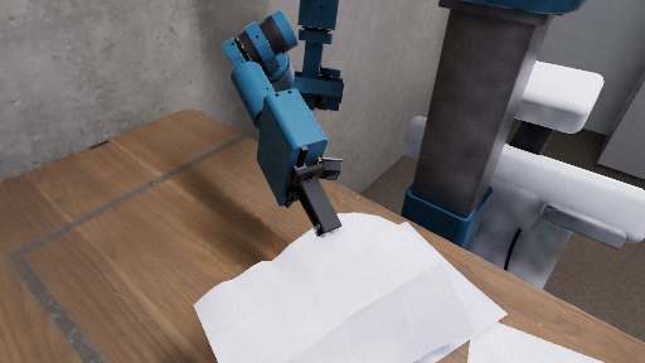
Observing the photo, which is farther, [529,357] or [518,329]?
[518,329]

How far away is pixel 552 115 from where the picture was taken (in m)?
0.736

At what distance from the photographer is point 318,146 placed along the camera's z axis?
1.430 ft

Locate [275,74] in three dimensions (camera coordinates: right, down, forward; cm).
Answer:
(-8.1, -18.4, 64.7)

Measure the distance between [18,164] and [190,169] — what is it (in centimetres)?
33.0

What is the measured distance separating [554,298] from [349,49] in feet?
3.891

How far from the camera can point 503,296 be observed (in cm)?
55.0

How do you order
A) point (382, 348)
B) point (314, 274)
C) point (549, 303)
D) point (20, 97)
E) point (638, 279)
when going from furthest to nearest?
point (638, 279)
point (20, 97)
point (549, 303)
point (382, 348)
point (314, 274)

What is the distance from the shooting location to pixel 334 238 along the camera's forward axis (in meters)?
0.439

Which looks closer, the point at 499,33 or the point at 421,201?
the point at 499,33

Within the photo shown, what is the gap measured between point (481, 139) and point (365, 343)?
388 millimetres

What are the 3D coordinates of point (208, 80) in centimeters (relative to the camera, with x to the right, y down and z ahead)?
(-30.9, -27.5, 101.8)

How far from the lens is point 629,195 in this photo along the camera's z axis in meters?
0.714

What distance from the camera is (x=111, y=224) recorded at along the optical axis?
64.7cm

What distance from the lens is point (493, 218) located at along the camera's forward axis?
849mm

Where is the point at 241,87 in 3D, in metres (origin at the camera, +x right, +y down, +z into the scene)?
(-0.113, -0.131, 0.524)

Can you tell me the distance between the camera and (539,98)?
0.732 m

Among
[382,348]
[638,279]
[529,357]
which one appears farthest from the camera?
[638,279]

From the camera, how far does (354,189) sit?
201.5 centimetres

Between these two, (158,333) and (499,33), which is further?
(499,33)

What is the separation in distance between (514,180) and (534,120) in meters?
0.134

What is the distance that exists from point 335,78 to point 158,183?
43.5 cm

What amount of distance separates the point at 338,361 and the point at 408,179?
73.87 inches
